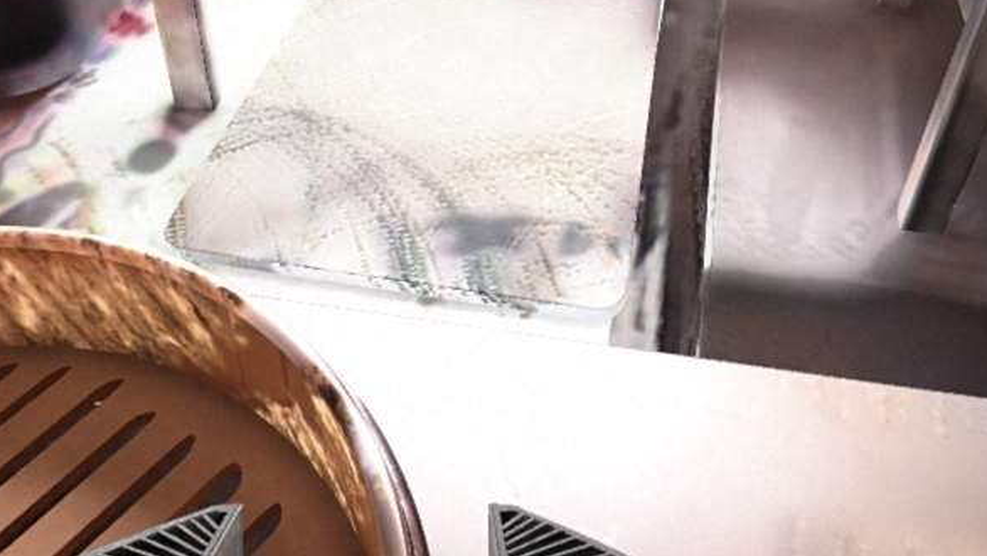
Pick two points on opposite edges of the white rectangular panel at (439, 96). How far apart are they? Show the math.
Physical span ≈ 23.0 cm
Opposite edges: (259, 75), (646, 121)
Apparent span = √((646 − 259)² + (121 − 75)²) = 390 px
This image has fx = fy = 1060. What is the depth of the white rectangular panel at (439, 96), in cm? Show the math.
Distance from the camera = focal length × physical span ÷ apparent span = 1060 × 23.0 ÷ 390 = 62.5 cm
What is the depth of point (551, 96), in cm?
62.1
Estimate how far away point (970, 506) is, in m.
0.274
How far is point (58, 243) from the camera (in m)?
0.248
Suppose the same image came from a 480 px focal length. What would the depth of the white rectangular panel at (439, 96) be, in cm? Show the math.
Distance from the camera = focal length × physical span ÷ apparent span = 480 × 23.0 ÷ 390 = 28.3 cm
